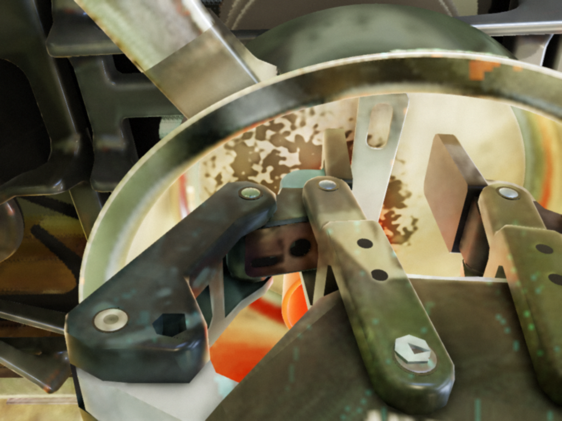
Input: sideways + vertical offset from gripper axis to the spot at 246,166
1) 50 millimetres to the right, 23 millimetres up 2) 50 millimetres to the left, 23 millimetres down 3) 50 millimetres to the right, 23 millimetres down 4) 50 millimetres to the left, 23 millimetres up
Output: 2
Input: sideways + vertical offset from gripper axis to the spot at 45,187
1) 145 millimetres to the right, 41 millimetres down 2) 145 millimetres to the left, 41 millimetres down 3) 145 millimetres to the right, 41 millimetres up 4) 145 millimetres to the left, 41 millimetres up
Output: 2
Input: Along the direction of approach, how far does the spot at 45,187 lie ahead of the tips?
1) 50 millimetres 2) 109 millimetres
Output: 1
